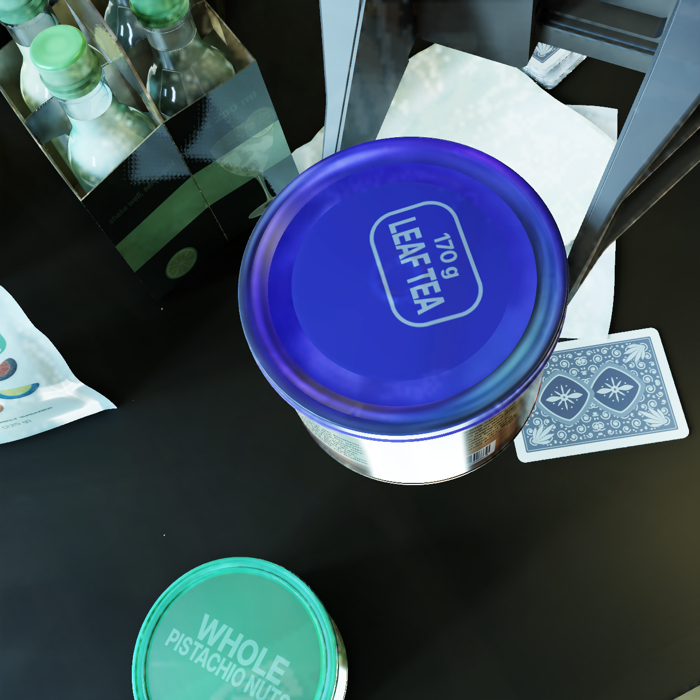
Quick check: width of the blue lidded container at [340, 266]? Reply in plain English.
Answer:
The true width of the blue lidded container at [340, 266] is 8.7 cm.
Find the distance between the blue lidded container at [340, 266] and the camera. Reply in plain English.
Answer:
The estimated depth of the blue lidded container at [340, 266] from the camera is 23.0 cm.
